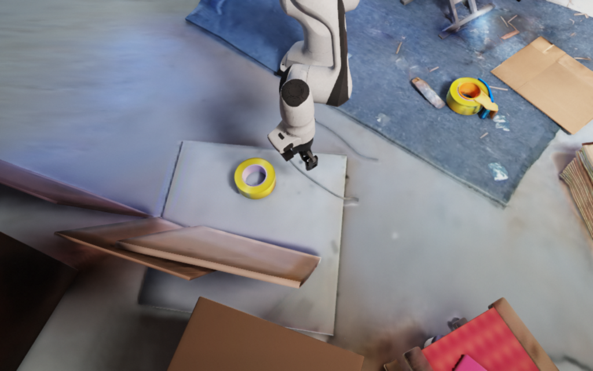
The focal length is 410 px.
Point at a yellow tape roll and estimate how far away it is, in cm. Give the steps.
Position in the image: (240, 172)
Edge pixels: (249, 158), (262, 198)
Size in pixels = √((262 - 249)² + (198 - 158)²) = 42 px
Actual size ≈ 14.2 cm
Distance from the camera = focal length · actual size / size in pixels = 410 · 14.2 / 42 = 138.6 cm
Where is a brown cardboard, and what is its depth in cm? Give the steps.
Position in the image: (252, 262)
Edge pixels: (149, 234), (313, 271)
Size in pixels = √((313 - 149)² + (271 - 234)²) = 168 px
Actual size ≈ 41.7 cm
Distance from the camera = focal length · actual size / size in pixels = 410 · 41.7 / 168 = 101.8 cm
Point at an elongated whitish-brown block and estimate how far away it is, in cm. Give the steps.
Position in the image: (418, 83)
Edge pixels: (415, 78), (442, 107)
Size in pixels = √((442 - 415)² + (107 - 78)²) = 40 px
Actual size ≈ 15.3 cm
Distance from the camera = focal length · actual size / size in pixels = 410 · 15.3 / 40 = 156.8 cm
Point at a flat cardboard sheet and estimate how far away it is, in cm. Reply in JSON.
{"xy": [545, 65], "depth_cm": 154.7}
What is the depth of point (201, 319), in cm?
81.0
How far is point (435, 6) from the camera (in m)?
1.724
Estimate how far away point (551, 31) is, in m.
1.627
